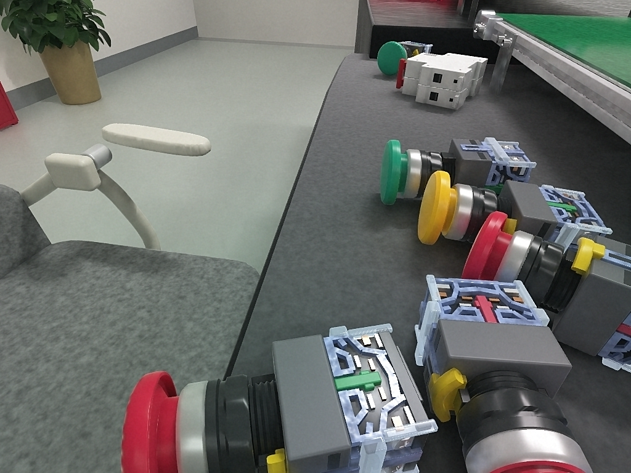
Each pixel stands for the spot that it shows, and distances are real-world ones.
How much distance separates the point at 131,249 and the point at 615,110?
642 mm

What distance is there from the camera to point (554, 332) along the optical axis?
0.500ft

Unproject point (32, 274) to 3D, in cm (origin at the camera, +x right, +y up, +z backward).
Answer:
(-43.5, -5.8, -57.9)

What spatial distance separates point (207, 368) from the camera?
45.3cm

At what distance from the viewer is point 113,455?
1.226ft

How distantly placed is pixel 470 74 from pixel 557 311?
0.297 m

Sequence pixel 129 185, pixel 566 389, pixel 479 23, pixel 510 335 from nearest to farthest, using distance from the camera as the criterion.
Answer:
pixel 510 335 → pixel 566 389 → pixel 479 23 → pixel 129 185

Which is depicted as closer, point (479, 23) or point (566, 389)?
point (566, 389)

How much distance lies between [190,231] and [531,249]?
56.09 inches

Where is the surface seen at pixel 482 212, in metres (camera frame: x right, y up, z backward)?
(0.081, 0.012, -0.183)

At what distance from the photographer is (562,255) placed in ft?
0.497

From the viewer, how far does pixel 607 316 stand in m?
0.137

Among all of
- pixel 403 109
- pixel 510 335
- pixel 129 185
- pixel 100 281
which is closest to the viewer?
pixel 510 335

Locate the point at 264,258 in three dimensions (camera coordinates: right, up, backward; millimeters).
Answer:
(-182, -80, -1332)

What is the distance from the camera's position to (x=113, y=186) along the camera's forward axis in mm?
586

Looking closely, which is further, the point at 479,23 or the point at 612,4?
the point at 612,4

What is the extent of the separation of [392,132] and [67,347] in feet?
1.535

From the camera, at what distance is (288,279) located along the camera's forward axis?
0.605 ft

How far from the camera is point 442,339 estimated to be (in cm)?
11.9

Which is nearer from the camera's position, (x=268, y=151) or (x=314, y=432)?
(x=314, y=432)

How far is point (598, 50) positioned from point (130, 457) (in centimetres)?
40.8

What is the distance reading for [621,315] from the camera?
13.4 cm
